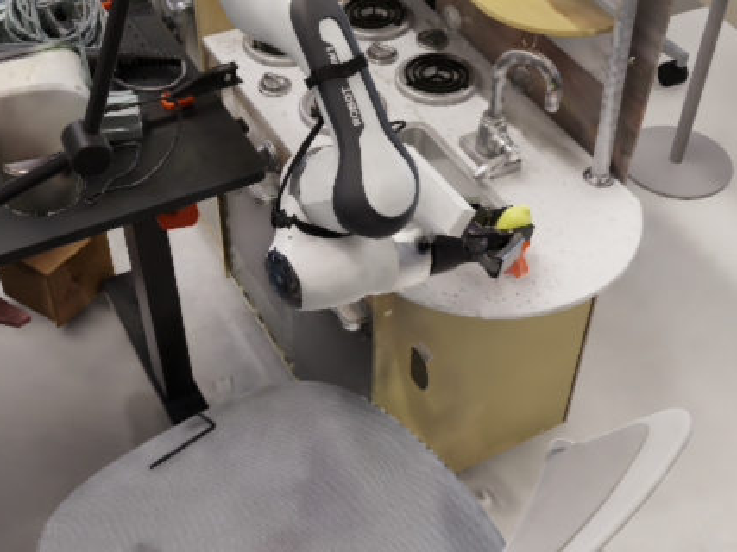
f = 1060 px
Distance from the lemon @ (515, 213) to the spot at (718, 344)?
A: 4.7 ft
B: 2.9 ft
=> B
How far off is the spot at (154, 316) from the faucet @ (496, 106)?
A: 0.8 ft
B: 2.1 ft
C: 1.3 ft
=> B
For the log: distance between the tap lever @ (504, 154) and the spot at (204, 116)?
A: 1.4 ft
B: 0.9 ft
C: 0.6 ft
=> A
Can you estimate how far the spot at (630, 359) is from the spot at (475, 47)?
A: 2.2 ft
B: 3.4 ft
C: 5.2 ft
=> A
How far does the lemon @ (515, 213) lie from the point of view of this shot?
A: 4.3 ft
B: 2.3 ft
=> A
I want to know how far the faucet @ (496, 106) is from the camera.
A: 2.6 ft
B: 4.8 ft
C: 0.7 ft
D: 1.4 ft
=> B
At what distance from the camera does the spot at (204, 116) appear?
A: 8.8 ft
B: 17.5 ft
C: 4.4 ft
=> C
Next: depth of the spot at (630, 359) minus depth of the spot at (154, 316).
A: 0.2 ft
B: 1.0 ft
C: 0.4 ft
=> B
